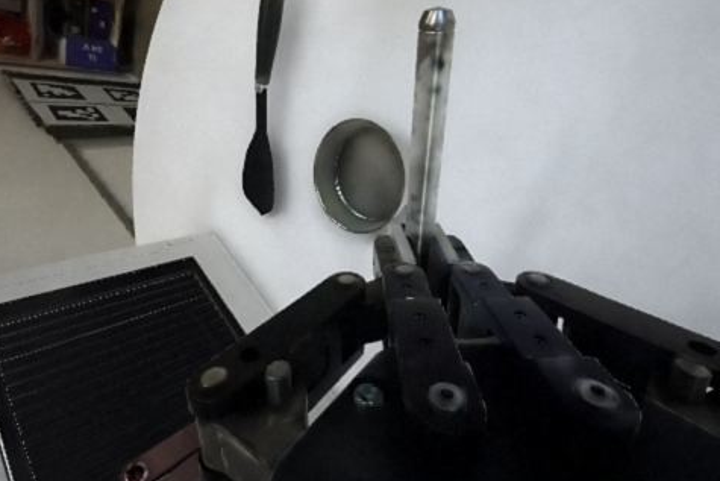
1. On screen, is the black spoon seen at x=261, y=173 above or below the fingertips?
above
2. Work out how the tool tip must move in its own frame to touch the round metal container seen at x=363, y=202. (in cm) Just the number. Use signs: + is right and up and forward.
[-0.4, -4.3, 18.3]
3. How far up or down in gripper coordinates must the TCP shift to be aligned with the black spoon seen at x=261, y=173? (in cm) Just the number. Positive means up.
-3.6
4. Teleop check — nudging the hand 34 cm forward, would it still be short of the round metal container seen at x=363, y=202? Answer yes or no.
no
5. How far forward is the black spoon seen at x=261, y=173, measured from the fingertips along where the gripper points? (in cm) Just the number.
25.7
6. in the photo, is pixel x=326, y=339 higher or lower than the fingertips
lower
